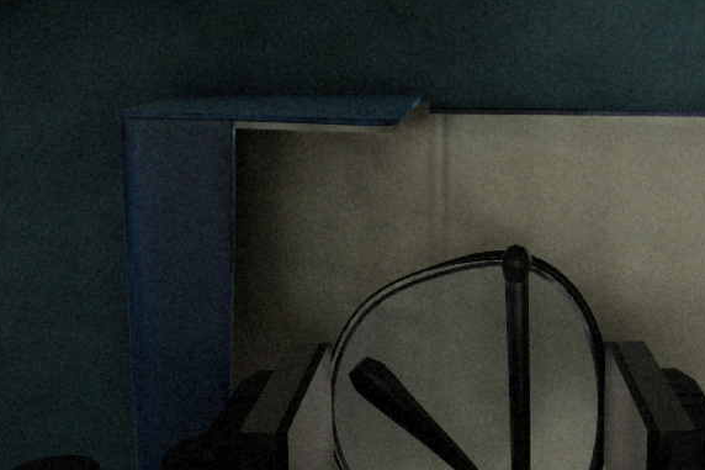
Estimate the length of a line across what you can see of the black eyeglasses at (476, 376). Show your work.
Actual size: about 4.8 cm
Edges: (331, 376), (604, 376)
Size in pixels = 604 - 331 = 273 px
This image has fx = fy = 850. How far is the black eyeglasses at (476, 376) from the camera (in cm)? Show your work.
Distance = focal length * actual size / size in pixels = 850 * 4.8 / 273 = 14.9 cm
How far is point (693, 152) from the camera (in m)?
0.176
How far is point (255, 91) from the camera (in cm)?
17.9
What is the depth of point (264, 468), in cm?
10.2
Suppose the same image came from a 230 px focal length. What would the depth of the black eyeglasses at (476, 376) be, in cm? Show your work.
Distance = focal length * actual size / size in pixels = 230 * 4.8 / 273 = 4.0 cm
